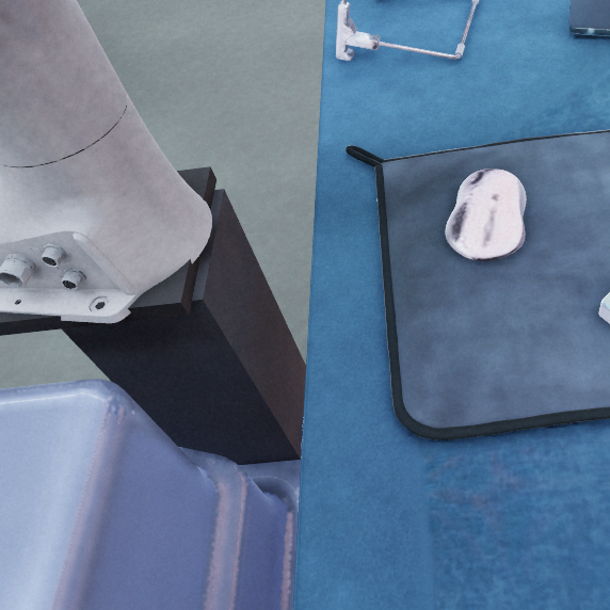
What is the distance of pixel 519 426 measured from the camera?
0.42 m

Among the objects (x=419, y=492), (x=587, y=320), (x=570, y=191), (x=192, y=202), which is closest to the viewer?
(x=419, y=492)

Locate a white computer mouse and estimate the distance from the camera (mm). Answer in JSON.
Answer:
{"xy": [499, 198], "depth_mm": 507}

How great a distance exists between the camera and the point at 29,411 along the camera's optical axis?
50.4 cm

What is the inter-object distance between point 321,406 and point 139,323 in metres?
0.21

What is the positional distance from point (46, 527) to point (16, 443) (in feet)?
0.24

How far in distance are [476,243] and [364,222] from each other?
0.12 meters

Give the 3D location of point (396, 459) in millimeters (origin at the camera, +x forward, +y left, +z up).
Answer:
(439, -64, -106)

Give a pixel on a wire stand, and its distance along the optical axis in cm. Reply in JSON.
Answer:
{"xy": [343, 22], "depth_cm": 69.8}

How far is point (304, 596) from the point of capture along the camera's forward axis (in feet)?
1.33

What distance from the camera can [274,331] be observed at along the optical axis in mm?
785

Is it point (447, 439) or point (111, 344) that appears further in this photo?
point (111, 344)

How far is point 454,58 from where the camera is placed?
69.0cm

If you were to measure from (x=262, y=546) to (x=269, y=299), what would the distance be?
0.900ft

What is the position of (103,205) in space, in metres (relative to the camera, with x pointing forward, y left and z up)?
(0.511, 0.151, 0.078)

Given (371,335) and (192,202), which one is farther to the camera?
(192,202)

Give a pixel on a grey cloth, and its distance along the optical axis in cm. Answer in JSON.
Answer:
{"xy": [603, 206], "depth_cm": 51.4}

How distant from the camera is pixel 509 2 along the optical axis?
74.4 cm

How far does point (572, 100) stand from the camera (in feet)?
2.00

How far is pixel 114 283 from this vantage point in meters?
0.56
